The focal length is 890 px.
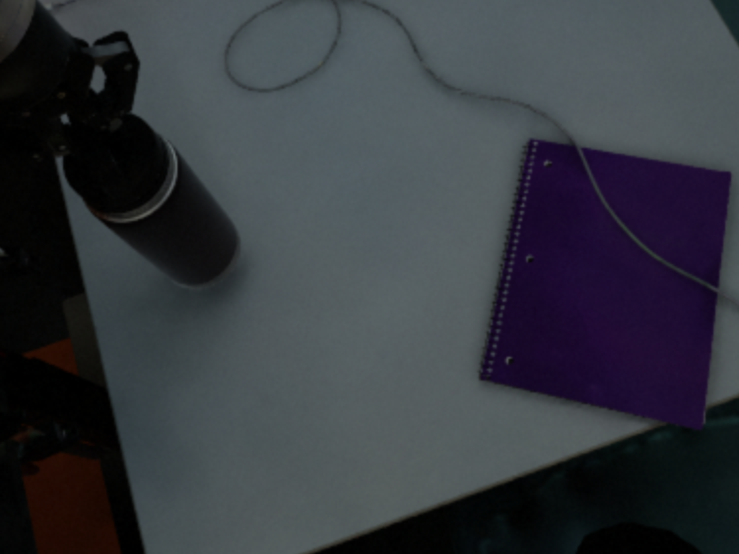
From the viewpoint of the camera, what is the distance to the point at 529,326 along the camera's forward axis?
880 millimetres

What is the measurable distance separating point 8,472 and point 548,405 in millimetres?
500

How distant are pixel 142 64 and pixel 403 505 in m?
0.580

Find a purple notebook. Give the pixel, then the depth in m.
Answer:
[596, 347], 0.868 m

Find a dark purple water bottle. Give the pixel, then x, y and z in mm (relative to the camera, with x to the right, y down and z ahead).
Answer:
(186, 247), at (-162, -26, 777)

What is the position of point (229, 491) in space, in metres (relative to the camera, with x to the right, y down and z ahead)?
(-0.136, 0.207, 0.874)

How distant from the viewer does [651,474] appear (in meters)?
1.095

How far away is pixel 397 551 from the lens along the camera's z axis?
5.078 ft

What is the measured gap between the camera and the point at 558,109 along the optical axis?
95.6 centimetres

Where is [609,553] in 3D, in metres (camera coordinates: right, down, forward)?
(0.262, 0.299, 1.005)

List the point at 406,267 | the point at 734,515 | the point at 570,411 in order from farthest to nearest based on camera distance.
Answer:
the point at 734,515, the point at 406,267, the point at 570,411

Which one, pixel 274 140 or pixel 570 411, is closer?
pixel 570 411

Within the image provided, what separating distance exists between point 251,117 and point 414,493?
44.4 cm

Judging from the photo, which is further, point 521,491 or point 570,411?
point 521,491

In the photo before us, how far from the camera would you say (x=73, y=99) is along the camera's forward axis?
568 millimetres

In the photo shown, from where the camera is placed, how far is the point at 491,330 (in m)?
0.882

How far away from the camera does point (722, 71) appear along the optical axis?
949 millimetres

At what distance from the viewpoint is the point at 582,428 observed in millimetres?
859

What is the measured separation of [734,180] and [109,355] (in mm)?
669
